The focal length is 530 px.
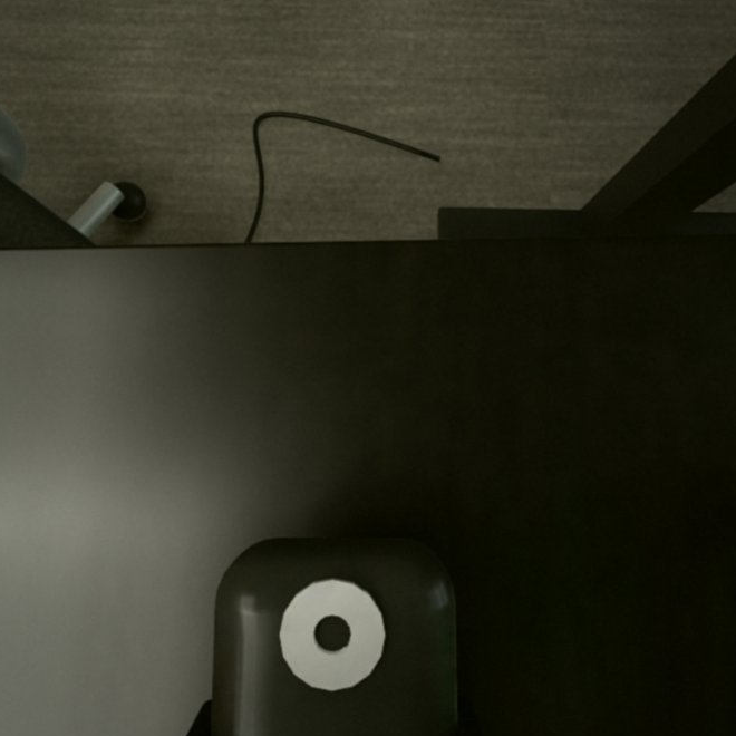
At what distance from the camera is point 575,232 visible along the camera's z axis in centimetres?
84.8

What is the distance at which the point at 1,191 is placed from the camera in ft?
1.854

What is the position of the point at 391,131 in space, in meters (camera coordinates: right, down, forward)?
(0.044, -0.432, 0.965)

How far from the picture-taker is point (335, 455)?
0.543 ft

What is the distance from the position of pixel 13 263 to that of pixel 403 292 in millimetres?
126

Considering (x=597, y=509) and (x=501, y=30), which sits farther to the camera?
(x=501, y=30)

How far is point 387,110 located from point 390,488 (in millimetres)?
952

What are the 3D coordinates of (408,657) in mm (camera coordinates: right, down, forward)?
(9, 61, 112)

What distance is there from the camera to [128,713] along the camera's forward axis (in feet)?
0.512

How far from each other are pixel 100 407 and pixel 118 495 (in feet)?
0.092

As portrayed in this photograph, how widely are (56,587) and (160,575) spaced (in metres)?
0.031

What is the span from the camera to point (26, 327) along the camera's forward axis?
16.9 cm

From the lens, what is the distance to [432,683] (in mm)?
112

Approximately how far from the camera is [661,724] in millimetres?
158

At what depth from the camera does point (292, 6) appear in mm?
991

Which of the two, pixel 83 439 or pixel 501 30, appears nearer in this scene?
pixel 83 439

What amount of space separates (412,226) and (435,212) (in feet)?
0.165

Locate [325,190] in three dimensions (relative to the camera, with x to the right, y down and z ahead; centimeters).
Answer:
(-7.7, -32.0, 95.0)

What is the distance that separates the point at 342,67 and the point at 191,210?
0.386 metres

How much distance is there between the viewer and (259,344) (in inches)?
6.67
